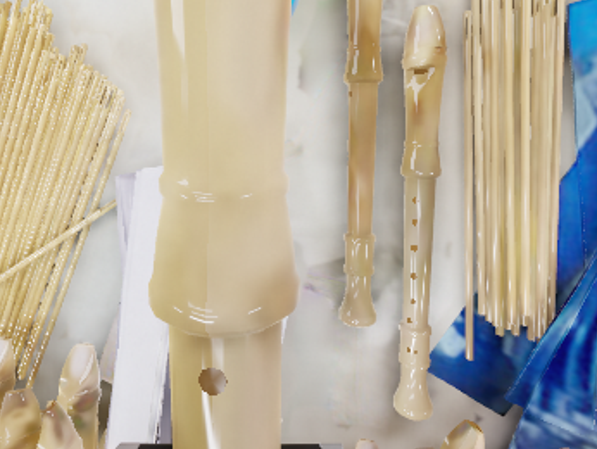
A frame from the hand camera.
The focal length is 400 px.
Question: Guess how far the thin beige rod at (x=539, y=246) is from the lens.
(A) 22.9cm
(B) 50.8cm
(C) 34.1cm
(D) 75.7cm
Answer: (C) 34.1cm

Question: Judge whether point (x=140, y=137) lies more than 10cm away from the camera.
(A) No
(B) Yes
Answer: (B) Yes

Question: Which is at a greater distance from the camera, point (x=513, y=106) or point (x=251, y=351)?
(A) point (x=251, y=351)
(B) point (x=513, y=106)
Answer: (B) point (x=513, y=106)

Question: Point (x=551, y=448) is further than point (x=16, y=18) by how much?
(A) 7.7cm
(B) 37.0cm
(C) 16.9cm
Answer: (A) 7.7cm

Question: Find the depth of point (x=247, y=373).
(A) 7.7cm
(B) 50.7cm
(C) 27.1cm
(D) 14.5cm
Answer: (A) 7.7cm

Question: please estimate depth for point (x=483, y=294)
(A) 35.3cm
(B) 7.9cm
(C) 16.7cm
Answer: (A) 35.3cm

Question: How far apart are point (x=140, y=137) and the thin beige rod at (x=539, y=246) in real space, point to point?
(A) 34.0cm
(B) 23.0cm
Answer: (A) 34.0cm

Question: Point (x=513, y=106) to point (x=483, y=294), how far?
(A) 7.9cm
(B) 15.3cm
Answer: (B) 15.3cm

